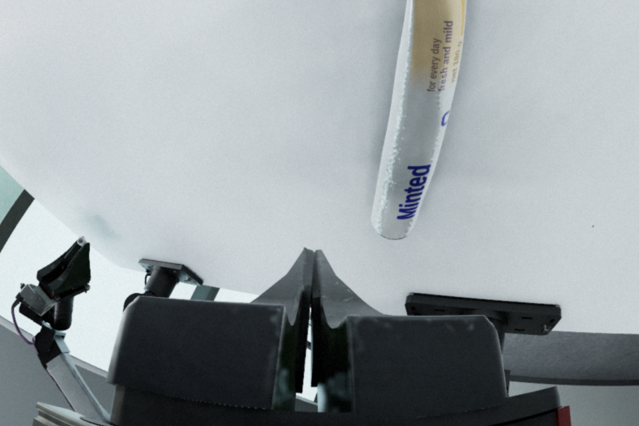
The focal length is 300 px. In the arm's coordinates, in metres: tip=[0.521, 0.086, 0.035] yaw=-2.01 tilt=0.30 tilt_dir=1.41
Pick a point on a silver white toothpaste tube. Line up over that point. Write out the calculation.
Silver white toothpaste tube: at (430, 28)
Where the gripper would land: (354, 133)
Offset right in the picture ≈ 0.027 m
Offset up in the picture ≈ 0.091 m
Picture right, in the arm's axes = (cos(yaw), sin(yaw)) = (cos(-2.01), sin(-2.01)) = (-0.425, -0.905)
Picture up, in the arm's axes = (-sin(yaw), cos(yaw)) = (0.905, -0.425)
Move = offset right * picture right + offset up * picture up = 0.027 * (-0.425, -0.905) + 0.091 * (0.905, -0.425) = (0.071, -0.063) m
New position = tip + move = (0.521, 0.086) + (0.071, -0.063) = (0.592, 0.023) m
Distance to move = sqrt(0.071^2 + (-0.063)^2) = 0.095 m
Lined up already (within 0.02 m)? 0.095 >= 0.02, so no
